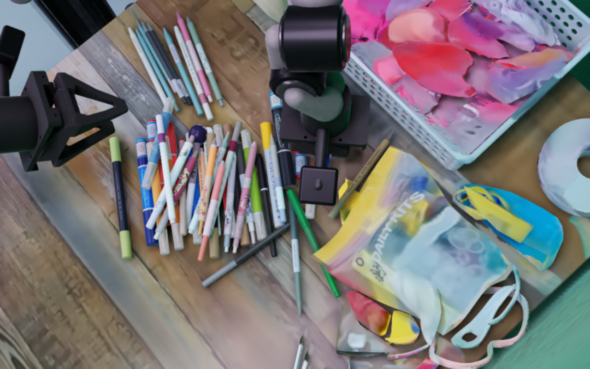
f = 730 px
**how far apart the teal pen @ [139, 27] and the white plastic basket @ [578, 45]
A rough figure will do.**
The Euclidean distance from the teal pen @ [139, 27] to the white plastic basket @ [578, 45] measures 24 inches.

**camera to point [445, 210] distance pls
A rough figure will do.**
Point [445, 210] lies at roughly 35 inches from the camera.

**How far away does the white plastic basket @ [578, 45] sit from the point where this was shot? A rough figure will do.**
The depth of the white plastic basket @ [578, 45] is 37 inches.

